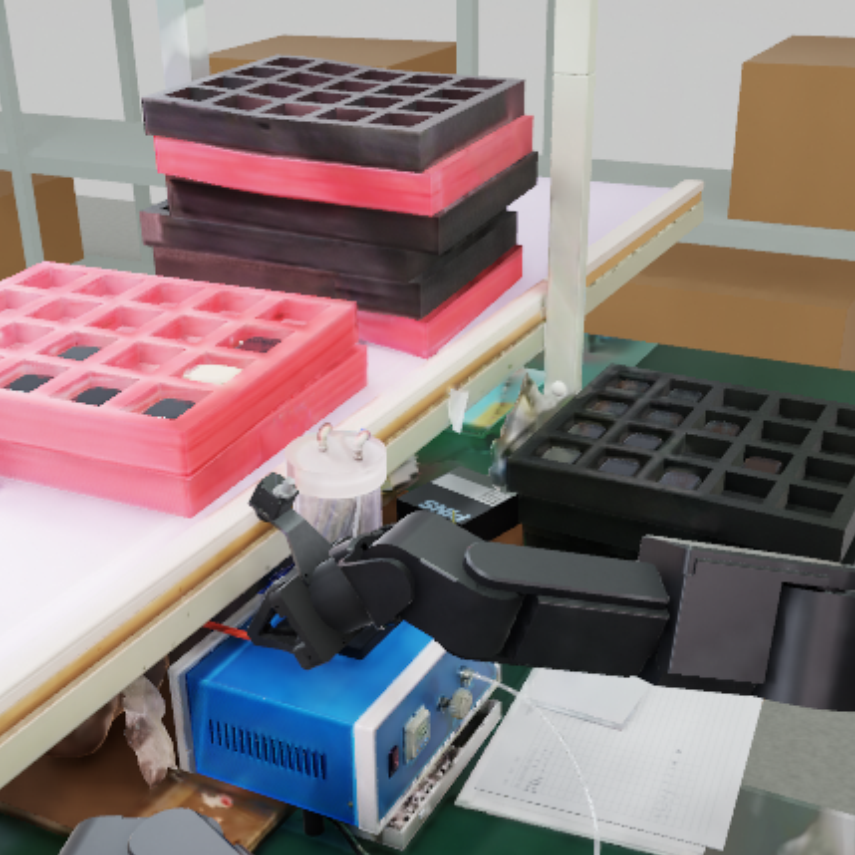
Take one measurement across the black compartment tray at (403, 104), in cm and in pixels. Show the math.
Actual size ≈ 37.0 cm
Opposite edges: (155, 93), (499, 129)
Size in the image = sqrt((499 - 155)^2 + (129 - 93)^2) = 346 px
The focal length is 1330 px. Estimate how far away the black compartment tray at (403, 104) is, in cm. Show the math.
Depth = focal length * actual size / size in the image = 1330 * 37.0 / 346 = 142.2 cm
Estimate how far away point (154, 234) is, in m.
1.494
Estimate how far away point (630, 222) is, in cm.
177.7
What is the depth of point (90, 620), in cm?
90.9
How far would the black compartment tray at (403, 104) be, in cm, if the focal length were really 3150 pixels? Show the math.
Depth = focal length * actual size / size in the image = 3150 * 37.0 / 346 = 336.8 cm
